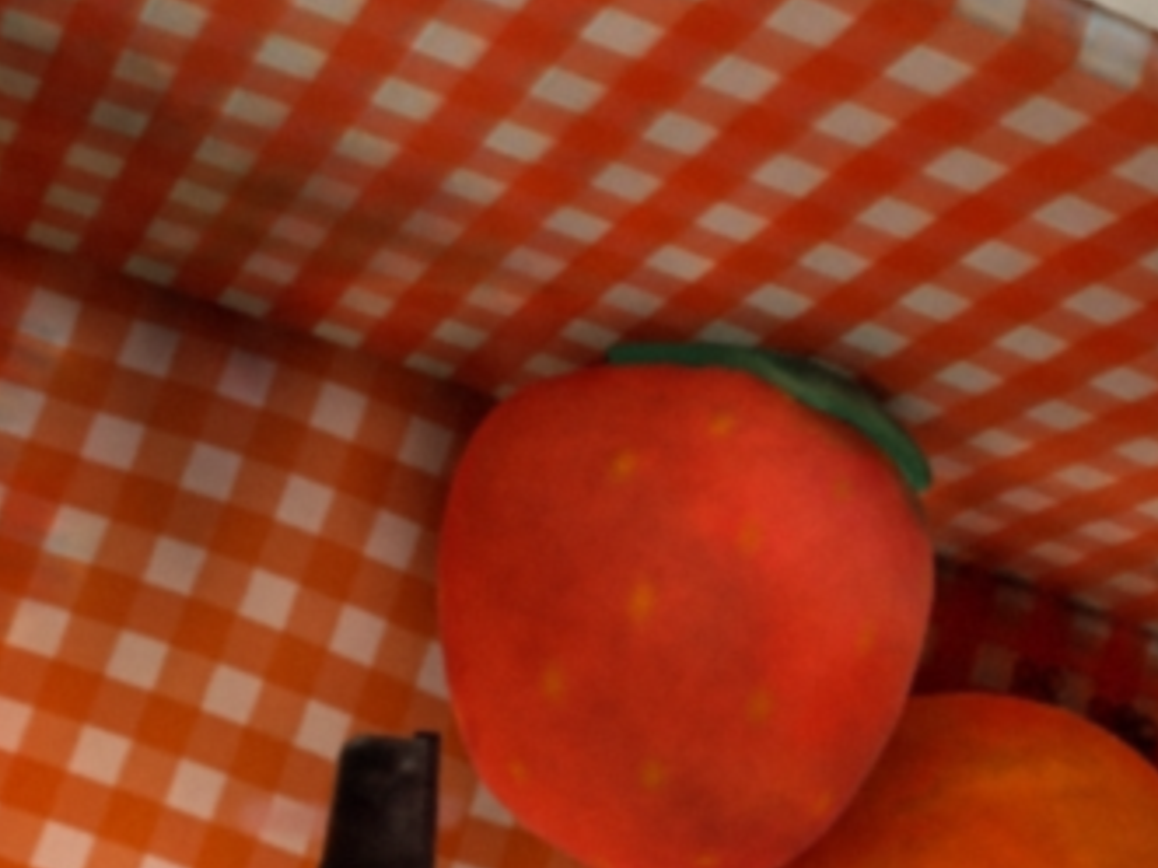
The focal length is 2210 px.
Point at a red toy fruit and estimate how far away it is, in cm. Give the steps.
Pixel: (617, 586)
Edges: (438, 616), (927, 616)
Apparent size = 927 - 438 = 489 px
Real size ≈ 4.6 cm
Depth = focal length × real size / apparent size = 2210 × 4.6 / 489 = 20.8 cm
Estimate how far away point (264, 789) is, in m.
0.23
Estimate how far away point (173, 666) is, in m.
0.23
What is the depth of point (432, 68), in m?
0.18
